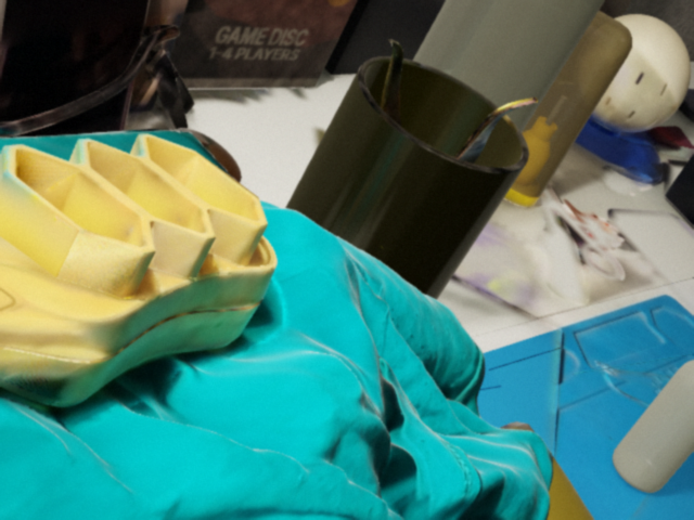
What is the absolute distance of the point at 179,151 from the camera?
0.297 m

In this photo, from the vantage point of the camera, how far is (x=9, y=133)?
41.8 centimetres

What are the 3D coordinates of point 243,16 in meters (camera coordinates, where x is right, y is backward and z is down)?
(-0.055, -0.630, -0.128)

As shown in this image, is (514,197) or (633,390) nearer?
(633,390)

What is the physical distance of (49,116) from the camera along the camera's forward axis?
1.488 feet

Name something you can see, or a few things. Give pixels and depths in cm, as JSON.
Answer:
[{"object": "yellow gadget", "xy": [133, 241], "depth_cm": 25.1}, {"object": "small white bottle", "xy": [654, 436], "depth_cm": 52.2}]

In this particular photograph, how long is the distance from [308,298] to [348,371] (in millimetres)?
36

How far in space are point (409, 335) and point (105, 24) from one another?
228 mm

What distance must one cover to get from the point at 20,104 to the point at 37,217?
0.269m

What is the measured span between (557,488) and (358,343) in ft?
0.605

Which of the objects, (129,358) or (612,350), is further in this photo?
(612,350)

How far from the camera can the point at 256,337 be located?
0.995ft

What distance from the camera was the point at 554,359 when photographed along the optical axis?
593mm

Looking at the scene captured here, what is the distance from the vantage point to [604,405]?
0.580 metres

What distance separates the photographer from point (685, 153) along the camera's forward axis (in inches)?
35.40

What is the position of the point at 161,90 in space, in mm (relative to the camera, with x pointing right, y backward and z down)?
(-91, -585, -83)

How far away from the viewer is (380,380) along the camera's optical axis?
31.5 centimetres
